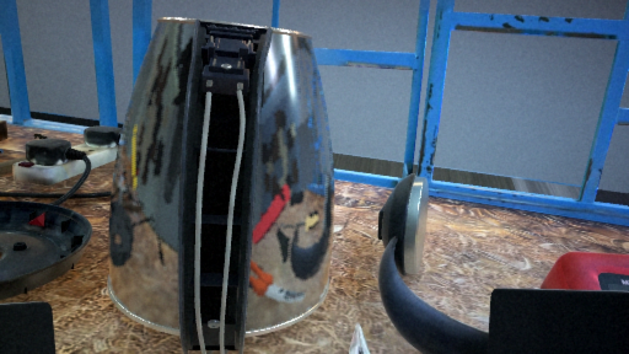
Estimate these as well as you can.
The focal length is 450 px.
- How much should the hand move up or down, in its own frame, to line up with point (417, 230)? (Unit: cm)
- You'd move 5.4 centimeters down.
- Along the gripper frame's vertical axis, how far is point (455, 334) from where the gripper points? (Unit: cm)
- Go 9.2 centimeters down.
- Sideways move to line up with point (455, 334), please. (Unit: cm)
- From here, 9.3 centimeters right.
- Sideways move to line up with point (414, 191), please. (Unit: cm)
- From here, 9.3 centimeters right.
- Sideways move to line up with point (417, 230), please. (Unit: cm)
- From here, 9.2 centimeters right.
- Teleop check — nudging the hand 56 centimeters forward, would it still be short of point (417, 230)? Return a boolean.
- false
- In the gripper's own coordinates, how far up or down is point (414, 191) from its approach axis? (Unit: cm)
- You'd move 2.4 centimeters down.
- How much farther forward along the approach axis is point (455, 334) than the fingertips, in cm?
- Still 17.6 centimeters.
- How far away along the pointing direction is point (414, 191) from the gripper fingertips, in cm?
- 29.4 centimeters in the pointing direction.
